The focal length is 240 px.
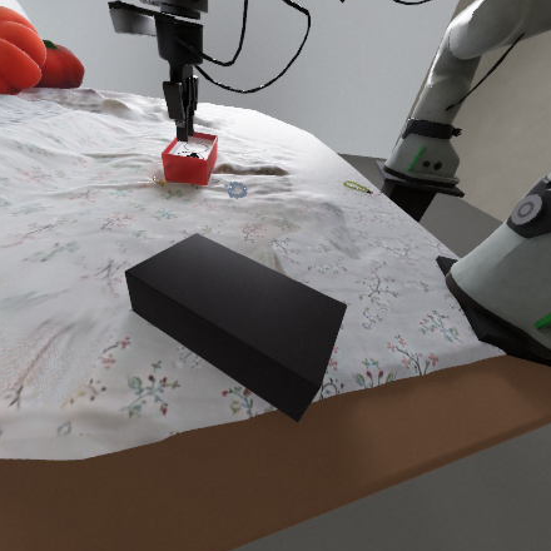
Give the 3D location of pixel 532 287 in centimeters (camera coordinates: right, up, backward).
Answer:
(27.7, -1.3, -28.9)

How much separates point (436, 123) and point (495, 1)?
0.742 ft

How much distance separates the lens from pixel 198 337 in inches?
7.69

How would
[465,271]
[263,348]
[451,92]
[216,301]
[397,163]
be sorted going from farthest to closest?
[397,163] > [451,92] > [465,271] > [216,301] > [263,348]

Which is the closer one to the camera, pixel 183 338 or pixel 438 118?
pixel 183 338

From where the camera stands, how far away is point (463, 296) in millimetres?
342

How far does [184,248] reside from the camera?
9.55 inches

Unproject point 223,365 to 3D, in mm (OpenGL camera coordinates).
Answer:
(-48, -76, -199)

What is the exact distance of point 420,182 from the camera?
0.763 metres

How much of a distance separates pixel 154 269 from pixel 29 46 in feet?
3.823

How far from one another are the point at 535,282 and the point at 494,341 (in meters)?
0.077

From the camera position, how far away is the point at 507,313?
30.7 cm

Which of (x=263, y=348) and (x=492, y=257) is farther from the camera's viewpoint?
(x=492, y=257)

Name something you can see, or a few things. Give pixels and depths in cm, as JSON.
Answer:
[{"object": "red open gift box", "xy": [189, 169], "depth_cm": 48.4}, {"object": "black box", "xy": [211, 291], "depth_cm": 20.5}]

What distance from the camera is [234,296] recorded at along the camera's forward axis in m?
0.208

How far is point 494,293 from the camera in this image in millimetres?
314

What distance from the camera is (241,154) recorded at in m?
0.699

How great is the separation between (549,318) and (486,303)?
1.97 inches
